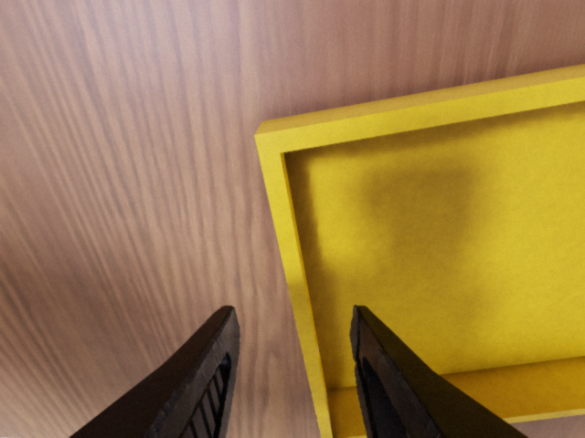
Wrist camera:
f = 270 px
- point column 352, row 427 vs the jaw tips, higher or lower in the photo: lower
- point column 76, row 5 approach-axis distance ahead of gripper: 67 millimeters
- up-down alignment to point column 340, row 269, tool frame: 29 millimeters down
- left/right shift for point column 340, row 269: 29 millimeters to the right
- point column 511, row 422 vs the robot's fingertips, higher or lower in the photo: lower
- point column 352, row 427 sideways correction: 42 millimeters to the right
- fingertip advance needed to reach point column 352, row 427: 42 millimeters
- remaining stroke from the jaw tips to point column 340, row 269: 69 millimeters
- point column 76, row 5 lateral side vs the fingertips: left
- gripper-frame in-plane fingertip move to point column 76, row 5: 90 millimeters to the left, then 104 millimeters up
